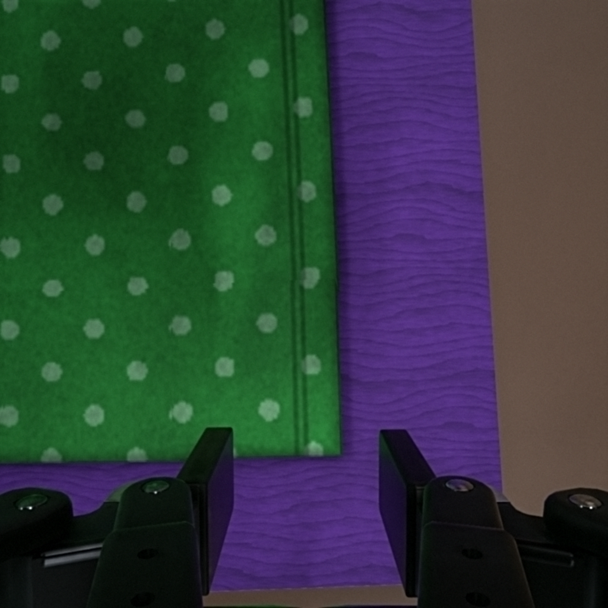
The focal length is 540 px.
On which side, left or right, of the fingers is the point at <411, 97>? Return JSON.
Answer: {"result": "right"}
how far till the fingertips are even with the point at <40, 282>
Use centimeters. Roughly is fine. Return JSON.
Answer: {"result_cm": 9}
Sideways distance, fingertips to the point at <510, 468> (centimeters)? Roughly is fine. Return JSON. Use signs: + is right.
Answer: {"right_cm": 12}
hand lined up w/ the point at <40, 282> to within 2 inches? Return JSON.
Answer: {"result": false}
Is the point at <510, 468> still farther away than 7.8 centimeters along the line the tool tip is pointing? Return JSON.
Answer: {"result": true}
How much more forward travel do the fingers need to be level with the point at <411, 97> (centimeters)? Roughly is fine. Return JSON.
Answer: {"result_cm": 10}
